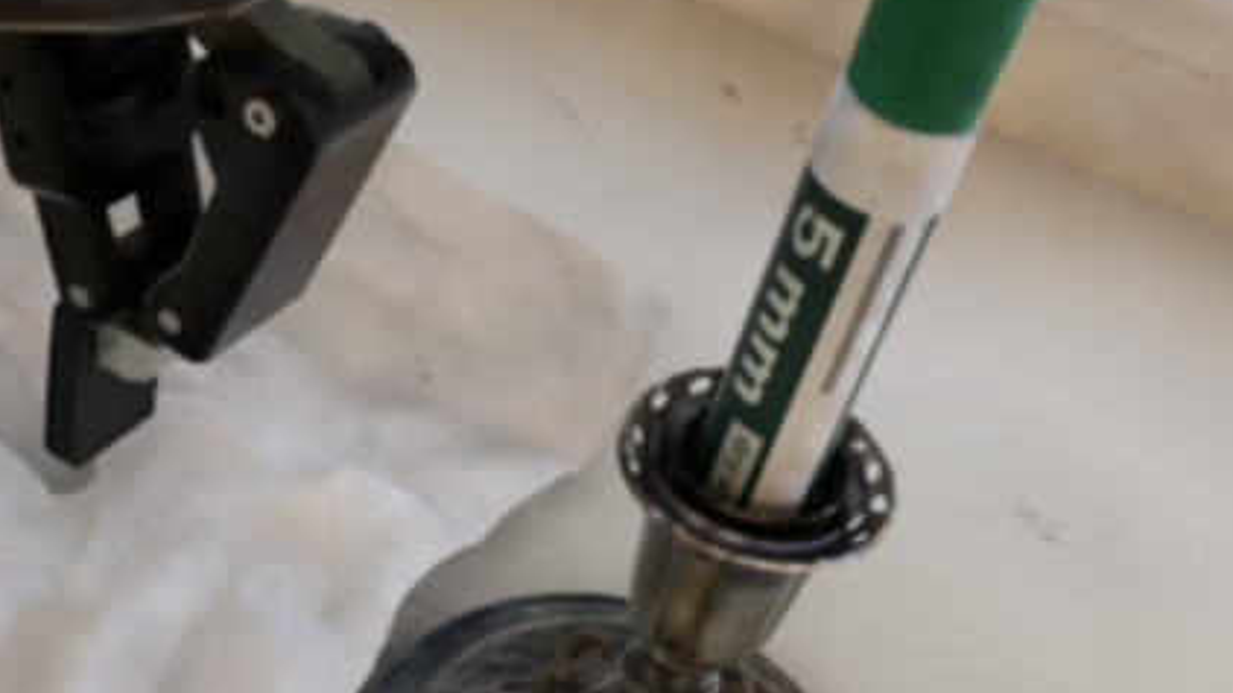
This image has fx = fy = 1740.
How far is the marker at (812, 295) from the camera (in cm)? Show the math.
Real span ≈ 1.7 cm
Endpoints: (763, 275), (889, 327)
Span in the image = √((889 − 763)² + (327 − 275)²) = 136 px
Depth = focal length × real span ÷ span in the image = 1740 × 1.7 ÷ 136 = 21.8 cm
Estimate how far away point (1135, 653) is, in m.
0.36
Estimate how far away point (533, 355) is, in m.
0.35
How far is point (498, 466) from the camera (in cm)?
33.6
